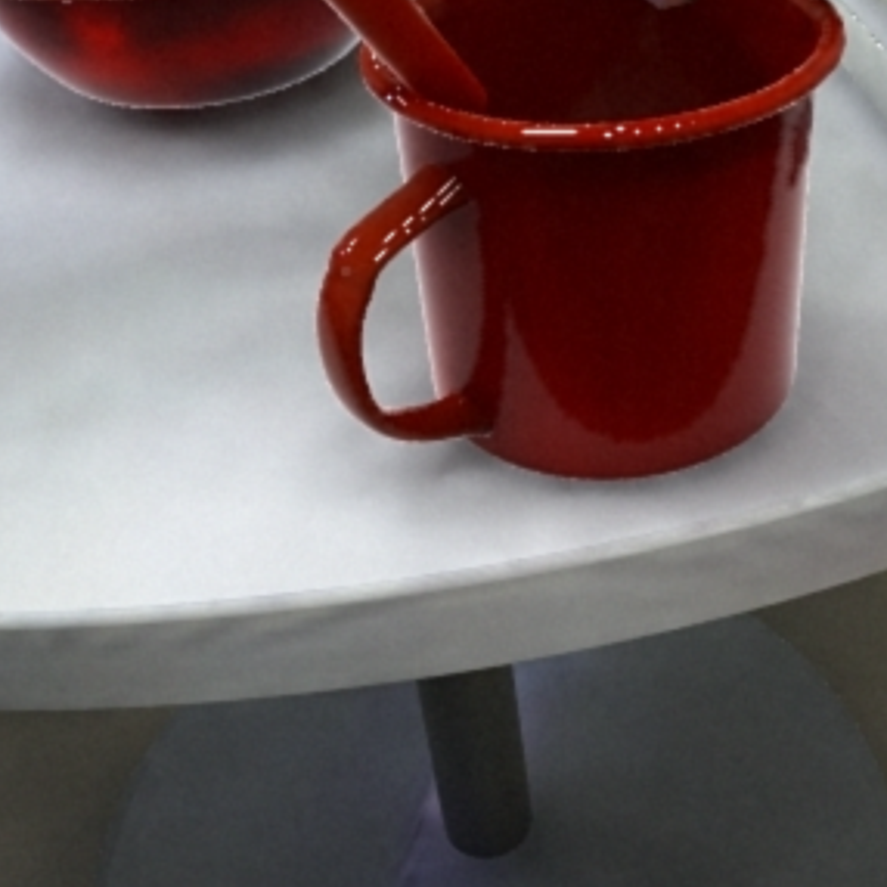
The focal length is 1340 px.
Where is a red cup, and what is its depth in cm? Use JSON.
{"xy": [637, 134], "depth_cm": 21.7}
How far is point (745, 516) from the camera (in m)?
0.256
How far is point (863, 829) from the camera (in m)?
0.977
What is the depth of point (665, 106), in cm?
30.3
